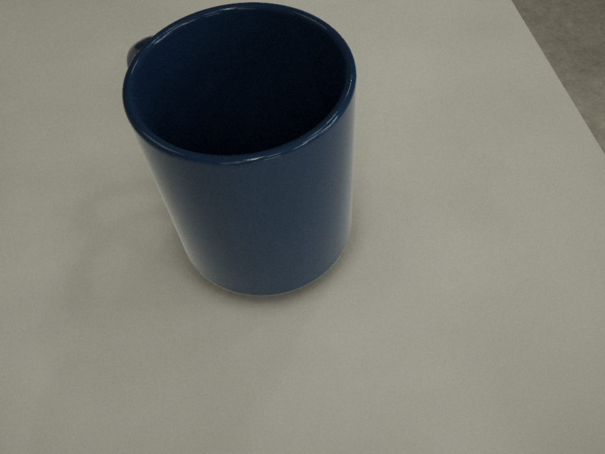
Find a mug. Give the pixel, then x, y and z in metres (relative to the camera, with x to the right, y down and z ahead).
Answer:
[210, 94], at (-0.039, -0.057, 0.238)

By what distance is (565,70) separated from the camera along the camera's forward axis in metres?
1.346

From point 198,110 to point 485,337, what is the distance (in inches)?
6.09

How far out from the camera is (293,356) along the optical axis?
0.231 metres

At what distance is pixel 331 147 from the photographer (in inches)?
7.19

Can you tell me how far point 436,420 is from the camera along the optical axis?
0.214 m

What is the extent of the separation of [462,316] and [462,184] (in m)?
0.071

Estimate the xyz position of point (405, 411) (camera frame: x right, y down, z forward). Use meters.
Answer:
(0.040, 0.072, 0.217)

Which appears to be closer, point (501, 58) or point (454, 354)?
point (454, 354)

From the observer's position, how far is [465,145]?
290 millimetres

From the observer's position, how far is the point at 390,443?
0.691 feet

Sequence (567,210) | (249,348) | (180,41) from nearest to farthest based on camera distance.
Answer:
(180,41) → (249,348) → (567,210)

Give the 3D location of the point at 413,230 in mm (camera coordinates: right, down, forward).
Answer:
(53, 2, 263)

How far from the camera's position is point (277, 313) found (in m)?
0.243

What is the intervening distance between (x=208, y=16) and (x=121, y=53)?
159mm

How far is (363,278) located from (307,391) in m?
0.056

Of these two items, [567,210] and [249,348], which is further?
[567,210]

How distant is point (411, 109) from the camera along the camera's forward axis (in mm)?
306
